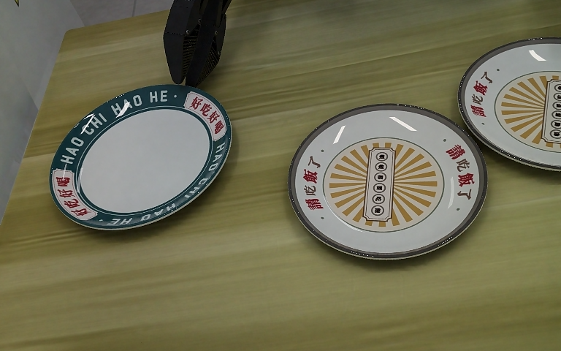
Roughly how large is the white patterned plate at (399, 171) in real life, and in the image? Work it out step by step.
True size ~ 17.8 cm
Edges: (287, 181), (487, 181)
Size in pixels = 487 - 287 = 200 px
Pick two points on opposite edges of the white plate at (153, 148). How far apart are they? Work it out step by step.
True size ~ 19.8 cm
Edges: (54, 200), (227, 113)
Size in pixels = sqrt((227 - 54)**2 + (200 - 113)**2) = 194 px
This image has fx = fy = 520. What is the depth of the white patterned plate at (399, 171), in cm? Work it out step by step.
Distance from the camera = focal length * true size / size in pixels = 520 * 17.8 / 200 = 46.3 cm
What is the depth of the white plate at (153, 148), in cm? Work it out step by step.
Distance from the camera = focal length * true size / size in pixels = 520 * 19.8 / 194 = 53.1 cm
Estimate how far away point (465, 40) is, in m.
0.60
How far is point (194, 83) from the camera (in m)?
0.61
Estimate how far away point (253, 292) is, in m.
0.45
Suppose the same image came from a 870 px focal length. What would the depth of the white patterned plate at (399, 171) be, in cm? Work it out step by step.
Distance from the camera = focal length * true size / size in pixels = 870 * 17.8 / 200 = 77.4 cm
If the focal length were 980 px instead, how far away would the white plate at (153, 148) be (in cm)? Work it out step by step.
Distance from the camera = focal length * true size / size in pixels = 980 * 19.8 / 194 = 100.0 cm
